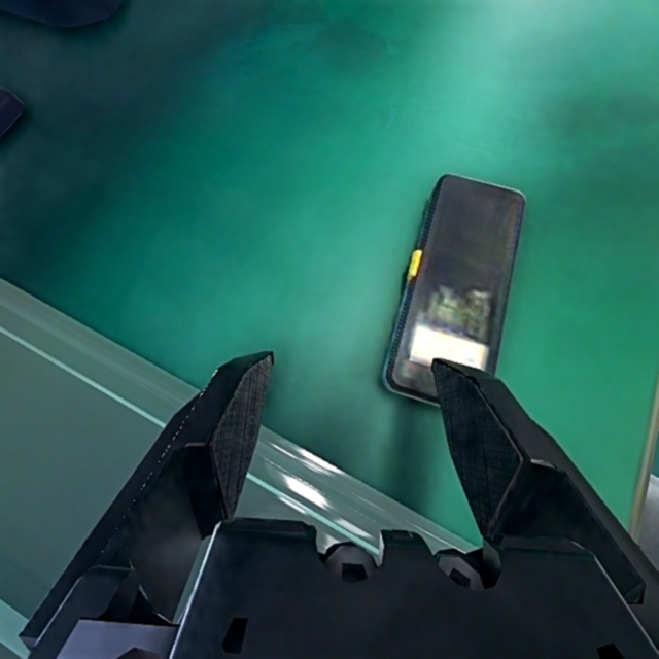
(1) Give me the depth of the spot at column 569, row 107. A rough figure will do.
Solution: 18 cm.
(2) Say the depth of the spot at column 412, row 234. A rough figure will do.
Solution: 16 cm.
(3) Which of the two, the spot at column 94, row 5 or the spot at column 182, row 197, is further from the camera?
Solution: The spot at column 94, row 5.
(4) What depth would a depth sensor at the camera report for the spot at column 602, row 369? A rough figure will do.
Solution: 14 cm.
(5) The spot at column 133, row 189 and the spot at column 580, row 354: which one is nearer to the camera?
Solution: The spot at column 580, row 354.
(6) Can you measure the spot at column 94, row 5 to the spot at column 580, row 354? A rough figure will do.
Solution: 36 cm.
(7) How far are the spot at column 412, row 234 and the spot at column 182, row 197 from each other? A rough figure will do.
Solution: 13 cm.
